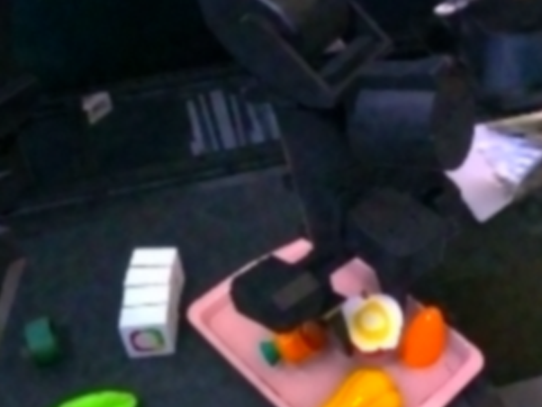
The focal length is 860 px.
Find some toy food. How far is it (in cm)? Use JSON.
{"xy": [374, 336], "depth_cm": 65.6}
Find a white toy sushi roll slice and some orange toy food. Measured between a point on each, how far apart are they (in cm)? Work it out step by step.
White toy sushi roll slice: at (138, 333), depth ≈ 67.7 cm
Orange toy food: at (417, 338), depth ≈ 67.0 cm
Gap across the image ≈ 21.9 cm
Depth gap = 67.7 - 67.0 = 0.7 cm
Straight-line distance = √(gap across the image² + depth gap²) = √(21.9² + 0.7²) = 21.9 cm
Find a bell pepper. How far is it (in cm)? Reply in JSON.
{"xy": [378, 403], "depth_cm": 63.3}
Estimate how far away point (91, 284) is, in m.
0.758
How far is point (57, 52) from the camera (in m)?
1.011
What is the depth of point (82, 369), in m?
0.688
